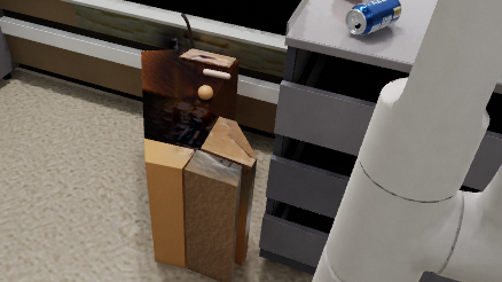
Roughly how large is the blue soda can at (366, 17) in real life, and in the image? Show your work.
Physical span ≈ 12.6 cm
Edges: (346, 25), (401, 5)
Apparent span = √((401 − 346)² + (25 − 5)²) = 59 px
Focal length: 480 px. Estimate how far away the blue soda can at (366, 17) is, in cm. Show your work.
Distance from the camera = focal length × physical span / apparent span = 480 × 12.6 / 59 = 102.5 cm
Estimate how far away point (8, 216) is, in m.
1.73
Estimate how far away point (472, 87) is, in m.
0.52
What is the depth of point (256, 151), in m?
2.03
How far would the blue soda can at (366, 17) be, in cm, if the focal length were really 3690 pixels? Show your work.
Distance from the camera = focal length × physical span / apparent span = 3690 × 12.6 / 59 = 788.0 cm
